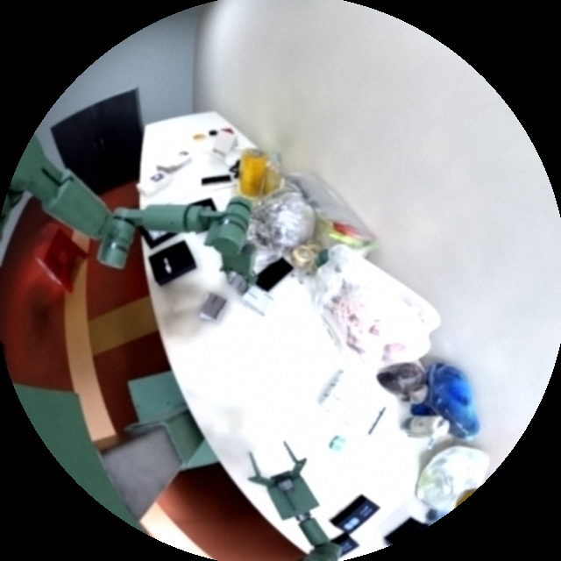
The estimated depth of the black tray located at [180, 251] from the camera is 71.8 cm.
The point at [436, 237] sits 48.9 cm from the camera.
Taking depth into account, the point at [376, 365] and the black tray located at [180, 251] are 85.7 cm apart.
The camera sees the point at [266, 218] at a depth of 71.7 cm.
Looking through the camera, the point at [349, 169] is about 69.4 cm away.
